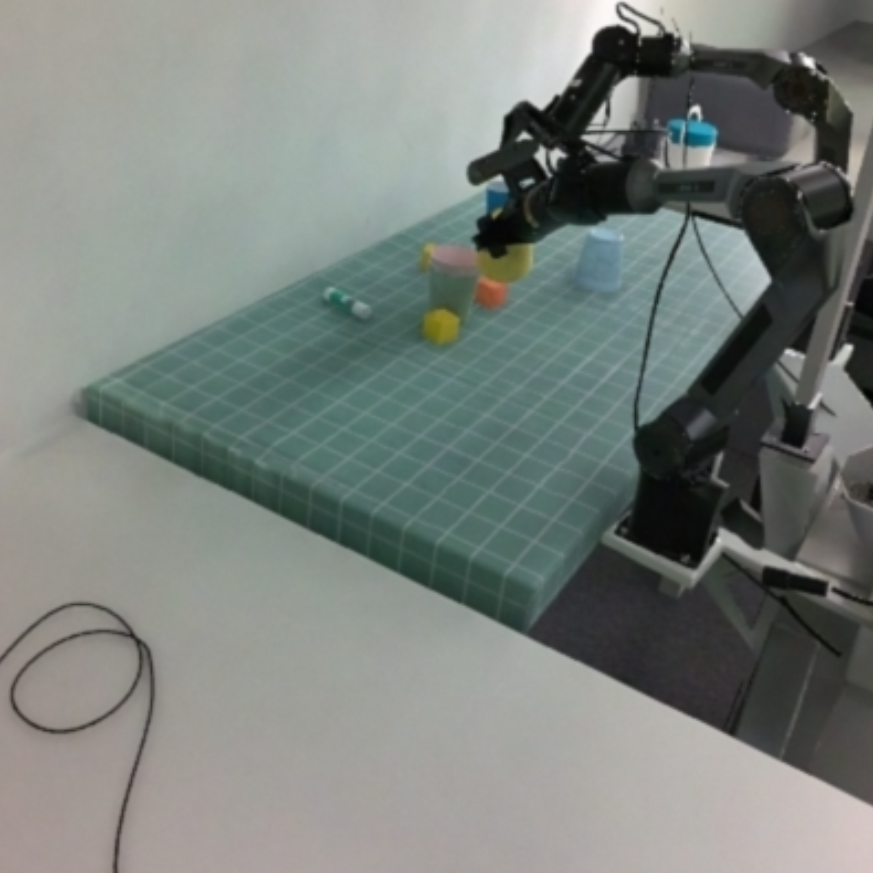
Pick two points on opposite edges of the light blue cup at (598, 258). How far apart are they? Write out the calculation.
Physical size ≈ 10.1 cm
Endpoints: (595, 291), (601, 227)
Size in the image = √((601 - 595)² + (291 - 227)²) = 64 px
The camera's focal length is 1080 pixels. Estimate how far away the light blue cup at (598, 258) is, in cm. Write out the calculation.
Distance from the camera = focal length × physical size / size in the image = 1080 × 10.1 / 64 = 170.4 cm
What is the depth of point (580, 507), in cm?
118.9
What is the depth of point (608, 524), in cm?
124.1
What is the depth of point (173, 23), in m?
1.260
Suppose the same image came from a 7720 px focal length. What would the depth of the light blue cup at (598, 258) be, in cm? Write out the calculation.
Distance from the camera = focal length × physical size / size in the image = 7720 × 10.1 / 64 = 1218.3 cm
